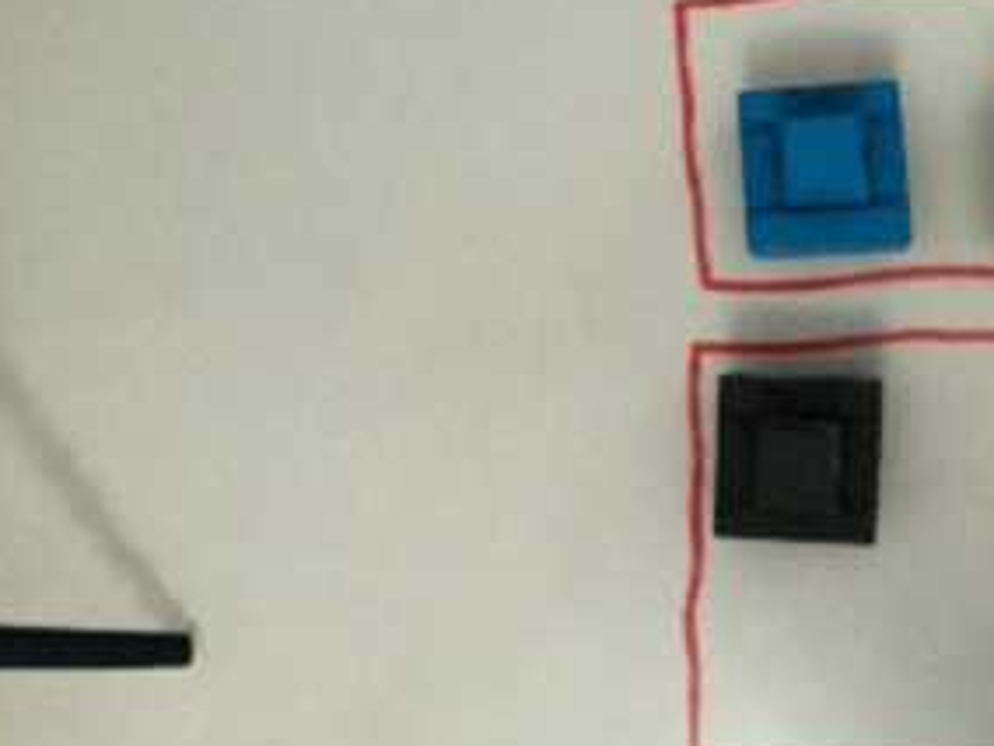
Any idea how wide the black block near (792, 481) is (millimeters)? 31 millimetres
